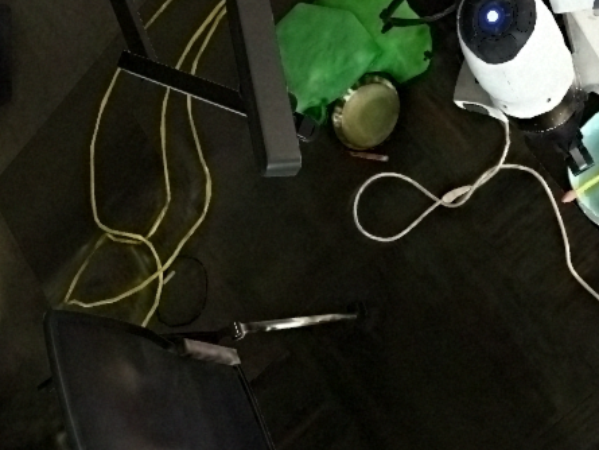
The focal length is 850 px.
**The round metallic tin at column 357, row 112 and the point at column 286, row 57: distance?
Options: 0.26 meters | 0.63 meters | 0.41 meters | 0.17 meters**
0.26 meters

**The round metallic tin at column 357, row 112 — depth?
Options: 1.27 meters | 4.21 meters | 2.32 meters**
2.32 meters

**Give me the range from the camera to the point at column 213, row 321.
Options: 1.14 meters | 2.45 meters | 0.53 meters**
2.45 meters

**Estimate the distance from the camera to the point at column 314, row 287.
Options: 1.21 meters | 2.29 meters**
2.29 meters

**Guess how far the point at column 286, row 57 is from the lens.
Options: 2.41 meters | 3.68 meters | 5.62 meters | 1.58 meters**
2.41 meters

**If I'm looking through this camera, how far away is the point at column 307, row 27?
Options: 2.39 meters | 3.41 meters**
2.39 meters

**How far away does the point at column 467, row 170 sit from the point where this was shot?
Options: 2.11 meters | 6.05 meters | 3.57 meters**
2.11 meters

